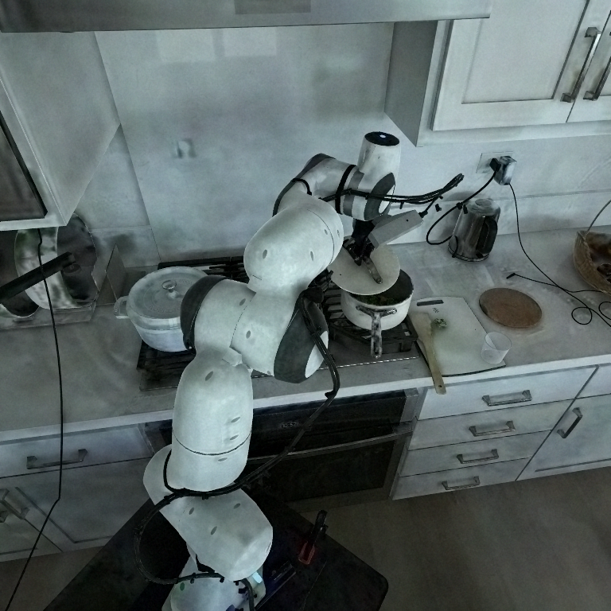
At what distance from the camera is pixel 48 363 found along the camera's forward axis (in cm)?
115.5

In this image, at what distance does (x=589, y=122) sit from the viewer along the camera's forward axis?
3.516 feet

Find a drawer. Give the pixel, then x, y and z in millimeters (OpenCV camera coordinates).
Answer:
[460,453], at (556, 533, 1491)

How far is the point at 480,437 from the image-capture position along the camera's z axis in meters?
1.428

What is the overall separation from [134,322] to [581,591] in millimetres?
1855

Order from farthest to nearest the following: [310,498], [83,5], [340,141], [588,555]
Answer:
1. [588,555]
2. [310,498]
3. [340,141]
4. [83,5]

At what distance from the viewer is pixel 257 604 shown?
2.871ft

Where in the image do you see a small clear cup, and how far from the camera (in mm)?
[495, 343], 1158 mm

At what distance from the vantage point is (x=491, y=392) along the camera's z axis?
4.087ft

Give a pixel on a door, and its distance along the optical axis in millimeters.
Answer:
[573, 443], 1595 millimeters

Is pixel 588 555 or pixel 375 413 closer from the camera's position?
pixel 375 413

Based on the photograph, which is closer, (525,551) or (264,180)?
(264,180)

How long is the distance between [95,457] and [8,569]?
0.931 m

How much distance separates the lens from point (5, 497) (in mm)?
1234

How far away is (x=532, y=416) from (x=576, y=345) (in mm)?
316

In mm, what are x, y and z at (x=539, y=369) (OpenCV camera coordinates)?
(658, 181, 1169)

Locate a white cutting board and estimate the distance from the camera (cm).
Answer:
(464,348), 118.0 cm

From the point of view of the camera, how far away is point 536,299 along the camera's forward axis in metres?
1.348

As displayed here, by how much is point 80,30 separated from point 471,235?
1238mm

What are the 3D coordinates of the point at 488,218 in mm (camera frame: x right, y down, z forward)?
(609, -289, 1377)

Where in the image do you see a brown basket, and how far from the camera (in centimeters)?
(585, 254), 136.8 centimeters

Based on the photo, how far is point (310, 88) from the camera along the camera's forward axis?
3.868 feet
